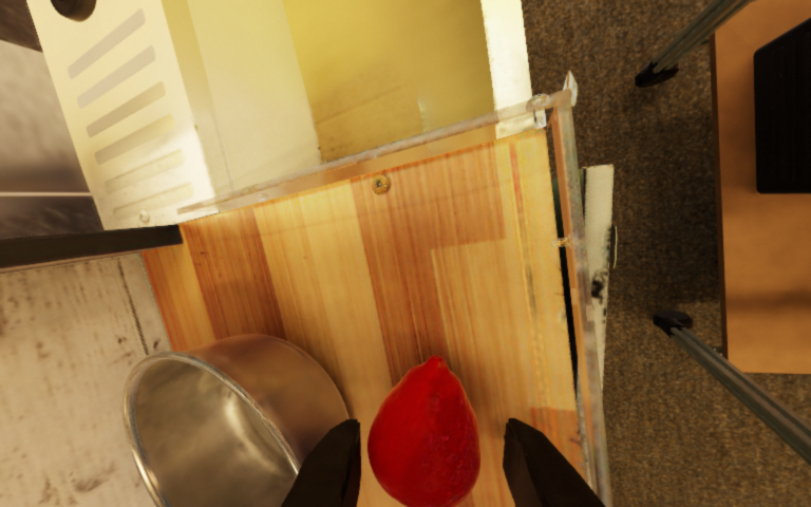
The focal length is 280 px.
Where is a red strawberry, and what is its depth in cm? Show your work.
Pixel: (432, 429)
Edges: (369, 430), (478, 430)
Apparent size = 478 - 369 = 109 px
Real size ~ 3.9 cm
Distance from the camera = focal length * real size / apparent size = 280 * 3.9 / 109 = 10.0 cm
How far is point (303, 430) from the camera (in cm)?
10.9
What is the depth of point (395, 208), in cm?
11.7
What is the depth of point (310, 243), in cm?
13.5
